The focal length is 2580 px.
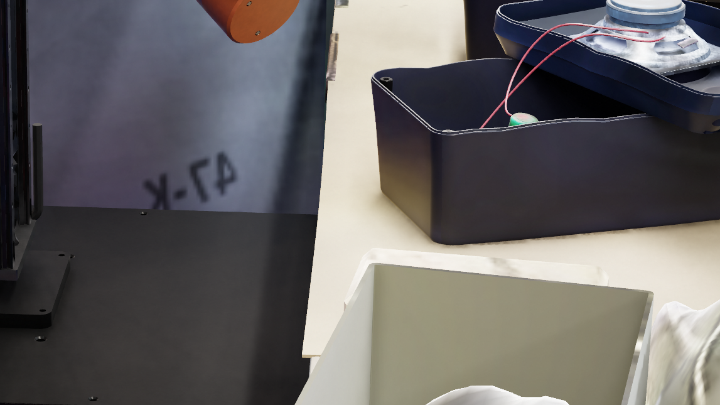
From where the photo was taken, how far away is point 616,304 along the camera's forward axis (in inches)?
56.38

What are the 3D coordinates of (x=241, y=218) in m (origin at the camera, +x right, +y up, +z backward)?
(-0.130, -0.017, -2.829)

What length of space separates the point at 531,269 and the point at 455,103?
0.355 metres

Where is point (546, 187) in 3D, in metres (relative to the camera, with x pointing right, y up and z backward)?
(0.127, 0.010, -1.759)

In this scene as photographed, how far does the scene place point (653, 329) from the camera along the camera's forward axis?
149.7 cm

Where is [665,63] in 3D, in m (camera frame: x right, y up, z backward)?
(0.215, 0.098, -1.815)

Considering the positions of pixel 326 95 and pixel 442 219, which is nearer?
pixel 442 219

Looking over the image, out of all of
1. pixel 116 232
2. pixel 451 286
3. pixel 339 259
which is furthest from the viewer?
pixel 116 232

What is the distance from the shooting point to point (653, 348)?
4.840ft

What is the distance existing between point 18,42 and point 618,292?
49.40 inches

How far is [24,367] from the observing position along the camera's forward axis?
96.06 inches

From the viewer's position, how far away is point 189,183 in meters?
3.062

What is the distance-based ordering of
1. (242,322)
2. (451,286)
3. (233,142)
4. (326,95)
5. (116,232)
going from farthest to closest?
(233,142) > (116,232) > (242,322) > (326,95) > (451,286)

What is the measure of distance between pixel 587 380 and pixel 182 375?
1028mm

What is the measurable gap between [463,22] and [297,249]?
0.548 meters

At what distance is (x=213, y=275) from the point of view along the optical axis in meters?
2.669

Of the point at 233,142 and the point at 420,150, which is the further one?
the point at 233,142

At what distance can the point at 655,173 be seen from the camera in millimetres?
1783

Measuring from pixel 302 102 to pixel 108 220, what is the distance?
1.257 ft

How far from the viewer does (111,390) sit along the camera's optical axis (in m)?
2.396

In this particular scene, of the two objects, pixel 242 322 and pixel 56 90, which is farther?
pixel 56 90

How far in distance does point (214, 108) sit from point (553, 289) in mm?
1642

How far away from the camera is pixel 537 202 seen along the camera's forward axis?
5.779 ft
